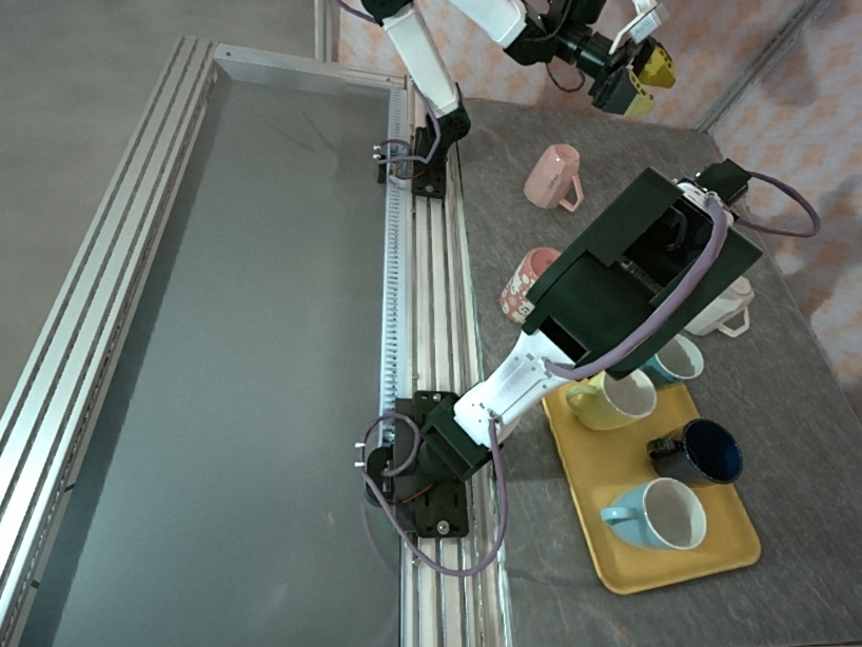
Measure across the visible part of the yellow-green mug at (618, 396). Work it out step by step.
Real size ~ 11.8 cm
Edge pixels: (576, 414), (651, 382)
Apparent size = sqrt((651 - 576)**2 + (414 - 382)**2) = 82 px
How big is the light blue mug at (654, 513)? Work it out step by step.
Real size ~ 12.6 cm
Edge pixels: (600, 513), (704, 513)
Apparent size = 704 - 600 = 104 px
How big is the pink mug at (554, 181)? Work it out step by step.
Real size ~ 12.6 cm
Edge pixels: (551, 208), (559, 144)
Apparent size = sqrt((559 - 551)**2 + (208 - 144)**2) = 64 px
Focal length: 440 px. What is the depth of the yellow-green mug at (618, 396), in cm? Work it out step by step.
Distance = focal length * real size / apparent size = 440 * 11.8 / 82 = 63.3 cm
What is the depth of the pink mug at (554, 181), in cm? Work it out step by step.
Distance = focal length * real size / apparent size = 440 * 12.6 / 64 = 86.6 cm
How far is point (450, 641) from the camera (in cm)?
53.7
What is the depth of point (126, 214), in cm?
76.5
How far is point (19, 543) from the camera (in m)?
0.519
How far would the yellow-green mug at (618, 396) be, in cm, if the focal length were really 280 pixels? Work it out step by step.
Distance = focal length * real size / apparent size = 280 * 11.8 / 82 = 40.3 cm
